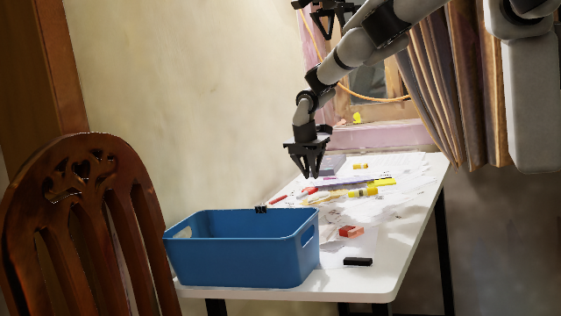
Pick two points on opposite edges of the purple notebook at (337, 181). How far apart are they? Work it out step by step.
Actual size ≈ 15.9 cm
Endpoints: (313, 185), (372, 177)
Size in pixels = sqrt((372 - 313)^2 + (185 - 177)^2) = 60 px
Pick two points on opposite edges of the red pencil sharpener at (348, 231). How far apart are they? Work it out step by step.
Actual size ≈ 5.1 cm
Endpoints: (339, 231), (364, 231)
Size in pixels = 364 - 339 = 25 px
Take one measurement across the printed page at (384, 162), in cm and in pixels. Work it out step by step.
Actual size ≈ 23.3 cm
Endpoints: (342, 165), (421, 160)
Size in pixels = sqrt((421 - 342)^2 + (165 - 160)^2) = 79 px
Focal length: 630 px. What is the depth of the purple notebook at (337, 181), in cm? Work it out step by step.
Distance = focal length * actual size / size in pixels = 630 * 15.9 / 60 = 166.9 cm
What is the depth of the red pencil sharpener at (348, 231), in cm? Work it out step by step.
Distance = focal length * actual size / size in pixels = 630 * 5.1 / 25 = 128.5 cm
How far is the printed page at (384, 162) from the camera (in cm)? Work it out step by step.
Distance = focal length * actual size / size in pixels = 630 * 23.3 / 79 = 185.8 cm
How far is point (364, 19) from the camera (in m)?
1.20
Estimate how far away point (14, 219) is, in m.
0.82
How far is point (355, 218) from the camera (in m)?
1.41
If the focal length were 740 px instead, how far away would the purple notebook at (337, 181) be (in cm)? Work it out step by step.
Distance = focal length * actual size / size in pixels = 740 * 15.9 / 60 = 196.1 cm
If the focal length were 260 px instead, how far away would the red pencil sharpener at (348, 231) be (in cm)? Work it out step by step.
Distance = focal length * actual size / size in pixels = 260 * 5.1 / 25 = 53.0 cm
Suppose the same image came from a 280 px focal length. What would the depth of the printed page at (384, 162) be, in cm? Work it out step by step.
Distance = focal length * actual size / size in pixels = 280 * 23.3 / 79 = 82.6 cm
